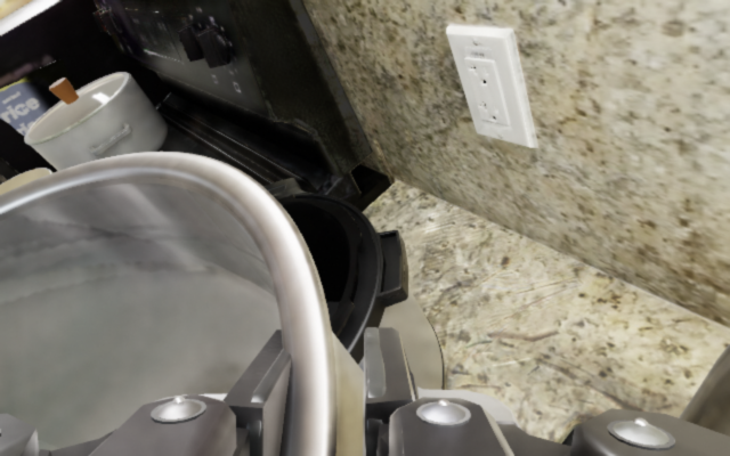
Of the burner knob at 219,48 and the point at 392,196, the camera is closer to the burner knob at 219,48.
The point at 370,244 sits 37 centimeters from the camera.
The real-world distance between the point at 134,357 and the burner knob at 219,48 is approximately 45 centimeters.
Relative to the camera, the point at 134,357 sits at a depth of 22 centimeters.
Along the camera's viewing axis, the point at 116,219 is 16 centimeters out.
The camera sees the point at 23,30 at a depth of 112 centimeters.
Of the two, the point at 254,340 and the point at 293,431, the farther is the point at 254,340.
